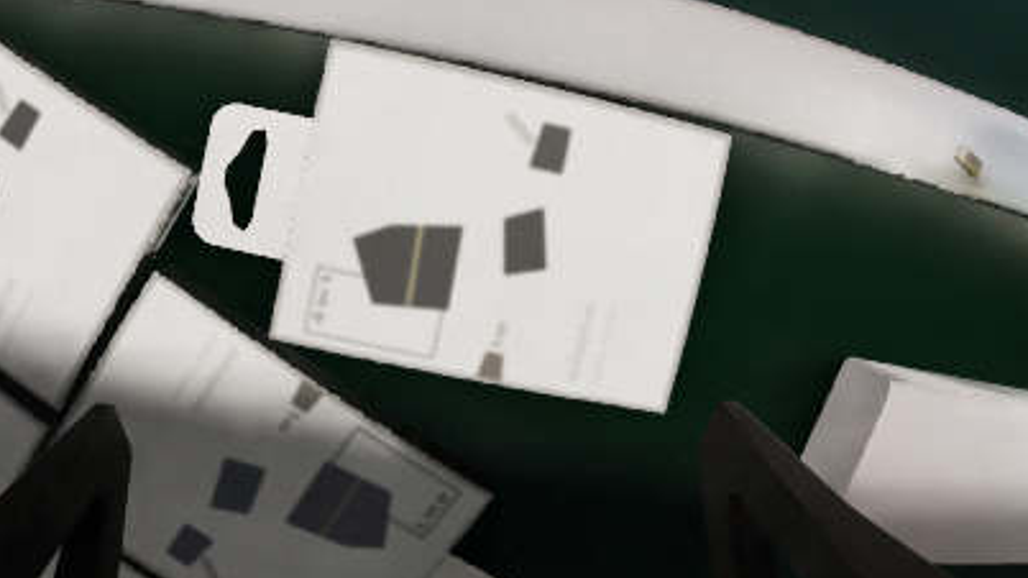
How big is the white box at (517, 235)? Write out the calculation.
True size ≈ 16.2 cm
Edges: (202, 165), (700, 276)
Size in the image = √((700 − 202)² + (276 − 165)²) = 510 px
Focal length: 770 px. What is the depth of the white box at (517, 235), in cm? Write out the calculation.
Distance from the camera = focal length × true size / size in the image = 770 × 16.2 / 510 = 24.5 cm
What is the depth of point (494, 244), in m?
0.236
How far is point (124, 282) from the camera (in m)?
0.234
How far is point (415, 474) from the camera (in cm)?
24.1
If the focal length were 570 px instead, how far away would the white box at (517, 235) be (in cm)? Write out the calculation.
Distance from the camera = focal length × true size / size in the image = 570 × 16.2 / 510 = 18.1 cm
